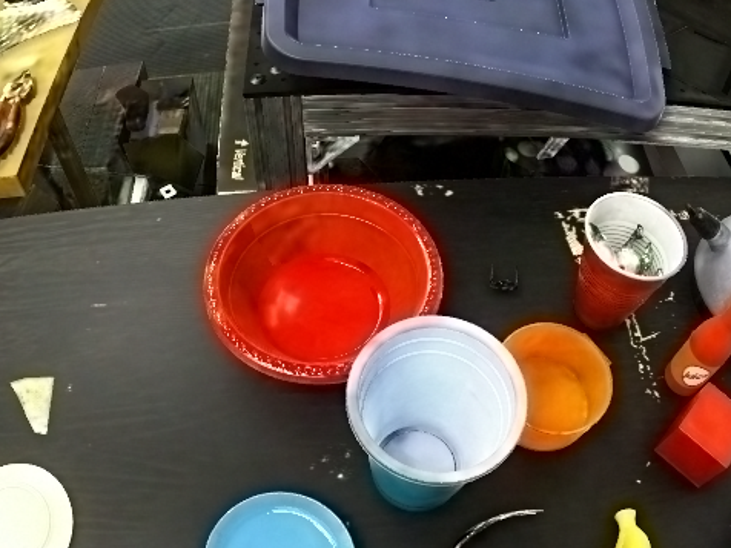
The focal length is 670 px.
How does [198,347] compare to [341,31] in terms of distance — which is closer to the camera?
[198,347]

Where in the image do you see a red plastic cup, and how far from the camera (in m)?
(601, 306), 0.480 m

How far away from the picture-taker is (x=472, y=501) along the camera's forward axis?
1.426 feet

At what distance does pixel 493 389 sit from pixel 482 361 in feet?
0.06

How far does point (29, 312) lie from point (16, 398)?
8.1 centimetres

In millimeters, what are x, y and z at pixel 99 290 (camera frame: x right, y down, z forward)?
(-223, 12, 529)

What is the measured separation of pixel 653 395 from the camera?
1.587 ft

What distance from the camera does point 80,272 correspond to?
1.770ft

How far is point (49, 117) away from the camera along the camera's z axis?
654 mm

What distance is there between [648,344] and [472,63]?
0.27 meters

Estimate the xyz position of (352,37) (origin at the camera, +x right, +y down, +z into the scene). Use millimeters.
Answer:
(-9, -196, 530)

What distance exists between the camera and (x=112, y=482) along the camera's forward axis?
434 mm

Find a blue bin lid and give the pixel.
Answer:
(588, 60)

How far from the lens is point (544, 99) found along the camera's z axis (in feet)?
1.71

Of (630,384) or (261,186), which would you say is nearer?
(630,384)

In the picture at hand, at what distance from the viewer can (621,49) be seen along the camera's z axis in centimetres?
57.8

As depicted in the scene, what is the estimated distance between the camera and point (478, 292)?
53.5cm

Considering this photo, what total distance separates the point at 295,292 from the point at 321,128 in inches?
6.64

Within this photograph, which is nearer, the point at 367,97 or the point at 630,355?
the point at 630,355
